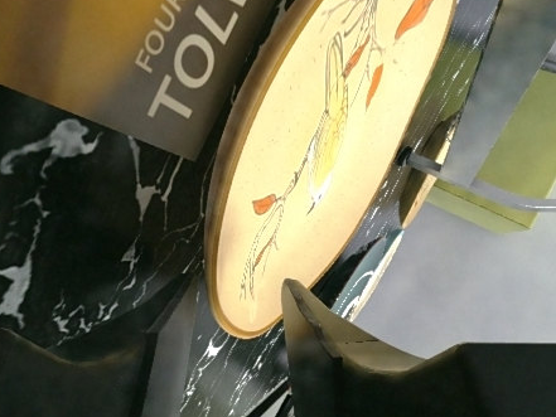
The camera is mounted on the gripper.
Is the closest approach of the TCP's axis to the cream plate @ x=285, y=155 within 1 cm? no
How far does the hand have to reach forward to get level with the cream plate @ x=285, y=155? approx. 5.0 cm
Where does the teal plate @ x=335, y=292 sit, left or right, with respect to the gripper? right
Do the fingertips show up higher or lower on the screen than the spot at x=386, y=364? higher
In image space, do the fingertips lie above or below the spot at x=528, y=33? below
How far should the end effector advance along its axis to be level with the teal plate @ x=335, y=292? approx. 12.6 cm
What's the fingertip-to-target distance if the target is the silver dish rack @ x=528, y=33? approx. 19.0 cm
